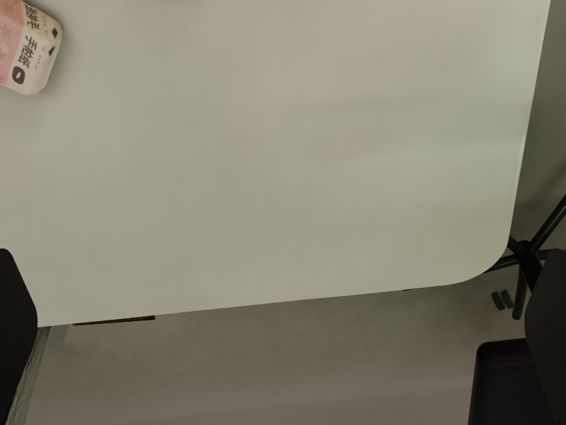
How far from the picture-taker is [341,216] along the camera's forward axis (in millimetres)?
486

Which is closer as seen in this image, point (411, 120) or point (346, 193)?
point (411, 120)

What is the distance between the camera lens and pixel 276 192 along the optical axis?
0.466 metres

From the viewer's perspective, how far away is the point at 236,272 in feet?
1.733

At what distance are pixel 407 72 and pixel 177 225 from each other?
221 mm

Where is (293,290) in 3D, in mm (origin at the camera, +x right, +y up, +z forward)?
(10, -73, 547)

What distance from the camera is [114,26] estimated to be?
14.57 inches

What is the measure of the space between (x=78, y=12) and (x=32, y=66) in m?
0.044

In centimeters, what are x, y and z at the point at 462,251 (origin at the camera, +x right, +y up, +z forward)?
(15.9, -3.5, 51.8)

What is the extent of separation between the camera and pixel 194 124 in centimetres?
42.1

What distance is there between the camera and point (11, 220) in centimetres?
47.9

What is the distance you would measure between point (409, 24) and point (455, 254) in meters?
0.228

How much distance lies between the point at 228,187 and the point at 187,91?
0.291ft

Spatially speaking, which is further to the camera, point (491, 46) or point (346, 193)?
point (346, 193)

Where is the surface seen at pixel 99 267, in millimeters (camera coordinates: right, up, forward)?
(-160, -48, 518)

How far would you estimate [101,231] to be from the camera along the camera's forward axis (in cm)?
49.0

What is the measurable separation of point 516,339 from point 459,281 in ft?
2.120

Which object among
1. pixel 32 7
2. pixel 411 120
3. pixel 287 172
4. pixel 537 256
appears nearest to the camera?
pixel 32 7

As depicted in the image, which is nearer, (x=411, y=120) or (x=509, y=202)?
(x=411, y=120)

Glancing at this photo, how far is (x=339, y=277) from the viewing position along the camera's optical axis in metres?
0.536

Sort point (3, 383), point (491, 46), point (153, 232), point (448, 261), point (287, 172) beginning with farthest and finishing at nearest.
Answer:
point (448, 261) → point (153, 232) → point (287, 172) → point (491, 46) → point (3, 383)

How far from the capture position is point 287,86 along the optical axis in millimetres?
402

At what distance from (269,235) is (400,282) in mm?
137
